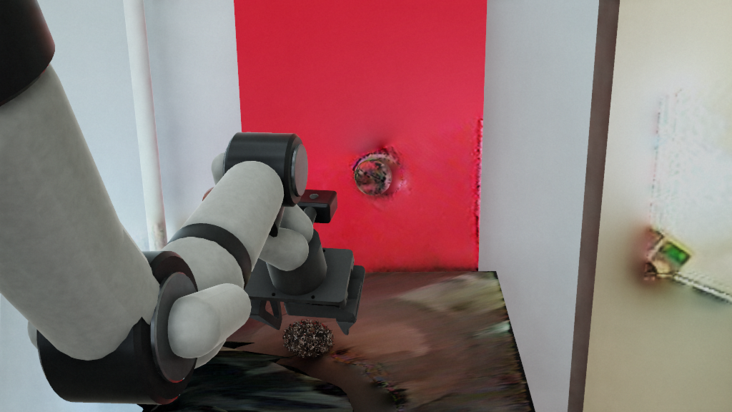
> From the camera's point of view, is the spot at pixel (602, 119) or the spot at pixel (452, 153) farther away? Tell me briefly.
The more distant is the spot at pixel (602, 119).
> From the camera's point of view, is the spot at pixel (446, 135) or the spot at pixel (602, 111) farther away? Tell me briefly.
The more distant is the spot at pixel (602, 111).
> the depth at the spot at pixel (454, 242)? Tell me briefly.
Somewhere near 1.175 metres.
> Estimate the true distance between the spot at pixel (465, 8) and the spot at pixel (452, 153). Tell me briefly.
I'd say 0.180 metres.
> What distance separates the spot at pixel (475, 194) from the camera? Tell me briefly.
Somewhere near 1.150 metres.
